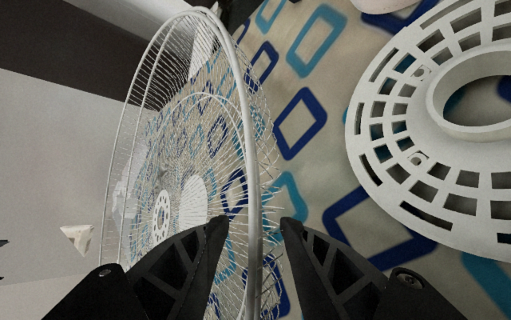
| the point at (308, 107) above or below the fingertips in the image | above |
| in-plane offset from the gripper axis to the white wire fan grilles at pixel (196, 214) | left by 7.5 centimeters and down by 6.9 centimeters |
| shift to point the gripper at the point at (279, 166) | right by 2.5 centimeters and up by 2.2 centimeters |
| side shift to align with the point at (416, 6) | right by 9.4 centimeters |
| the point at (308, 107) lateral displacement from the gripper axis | right by 4.7 centimeters |
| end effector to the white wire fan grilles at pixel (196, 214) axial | 15.5 centimeters |
